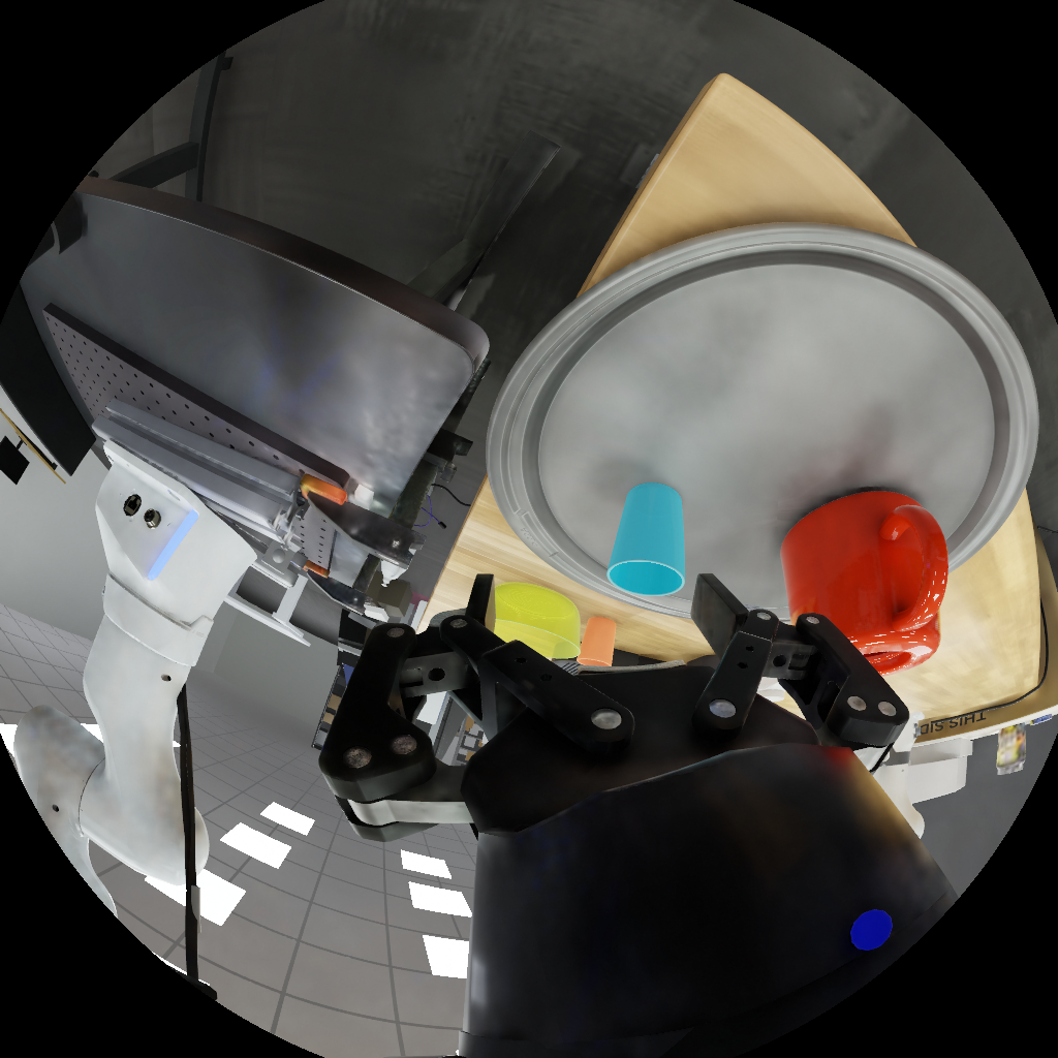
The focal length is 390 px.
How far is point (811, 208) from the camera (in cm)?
7.3
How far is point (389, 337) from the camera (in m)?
0.16
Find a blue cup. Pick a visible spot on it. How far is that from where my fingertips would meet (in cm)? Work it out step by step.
Where the fingertips would meet: pixel (594, 583), depth ≈ 17.2 cm
Blue cup: pixel (661, 529), depth ≈ 19.0 cm
Ahead = object depth - fingertip depth = 19.0 - 17.2 = 1.8 cm
Right of the fingertips ≈ 3.8 cm
Down from the fingertips ≈ -2.4 cm
Total distance = √(ahead² + right² + down²) = √(1.8² + 3.8² + (-2.4)²) = 4.8 cm
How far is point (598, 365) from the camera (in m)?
0.16
